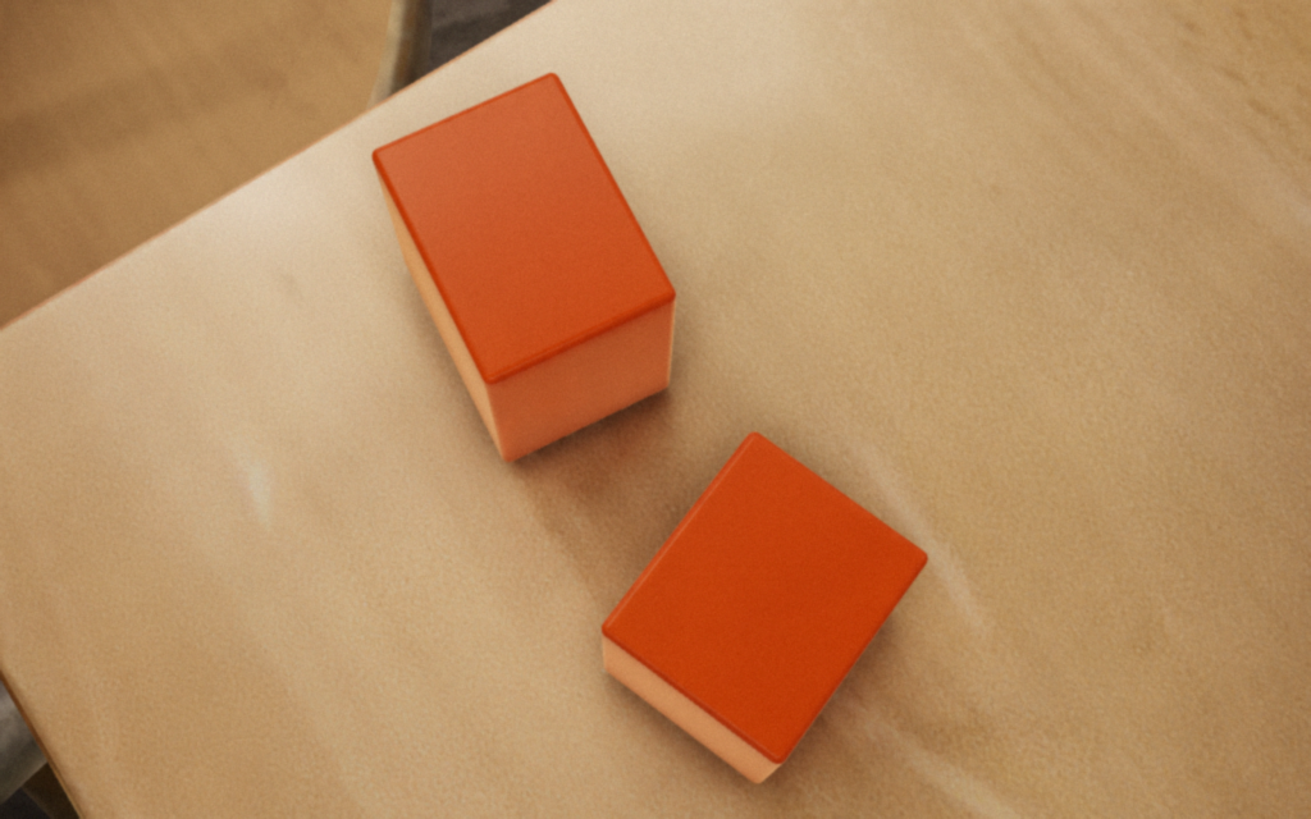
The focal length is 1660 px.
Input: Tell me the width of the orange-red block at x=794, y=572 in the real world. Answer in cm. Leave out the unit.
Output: 2.7
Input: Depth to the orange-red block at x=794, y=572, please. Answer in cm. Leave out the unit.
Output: 20.5
